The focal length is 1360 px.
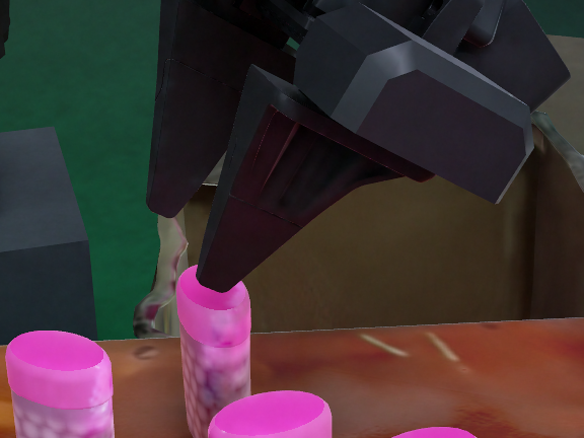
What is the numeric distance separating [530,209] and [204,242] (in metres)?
0.559

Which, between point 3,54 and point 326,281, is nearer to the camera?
point 3,54

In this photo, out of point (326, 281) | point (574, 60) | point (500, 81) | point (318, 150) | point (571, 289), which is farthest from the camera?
point (574, 60)

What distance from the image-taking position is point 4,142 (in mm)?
734

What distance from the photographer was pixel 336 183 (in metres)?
0.408

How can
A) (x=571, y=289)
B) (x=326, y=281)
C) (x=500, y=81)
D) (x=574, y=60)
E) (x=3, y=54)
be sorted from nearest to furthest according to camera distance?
(x=500, y=81) → (x=3, y=54) → (x=571, y=289) → (x=326, y=281) → (x=574, y=60)

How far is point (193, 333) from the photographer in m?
0.456

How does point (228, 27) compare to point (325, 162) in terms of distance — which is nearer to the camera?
point (325, 162)

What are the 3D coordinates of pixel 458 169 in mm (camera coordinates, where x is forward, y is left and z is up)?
(362, -44, 13)

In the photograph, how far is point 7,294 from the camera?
0.633 meters

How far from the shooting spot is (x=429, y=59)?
0.348 metres

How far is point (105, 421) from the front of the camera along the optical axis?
0.429 meters

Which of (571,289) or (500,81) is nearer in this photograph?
(500,81)

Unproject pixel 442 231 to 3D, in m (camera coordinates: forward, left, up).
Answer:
(0.955, -0.106, -0.009)

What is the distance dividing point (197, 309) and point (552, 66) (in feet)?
0.464

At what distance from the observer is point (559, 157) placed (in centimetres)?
88.7

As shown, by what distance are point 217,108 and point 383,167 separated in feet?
0.272

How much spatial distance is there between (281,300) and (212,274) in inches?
21.88

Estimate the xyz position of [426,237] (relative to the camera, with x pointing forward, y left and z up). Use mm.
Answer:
(956, -95, -13)

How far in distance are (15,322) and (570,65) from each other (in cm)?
142.7

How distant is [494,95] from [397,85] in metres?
0.032

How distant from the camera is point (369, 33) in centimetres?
35.4

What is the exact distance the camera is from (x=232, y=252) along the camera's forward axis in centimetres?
41.7
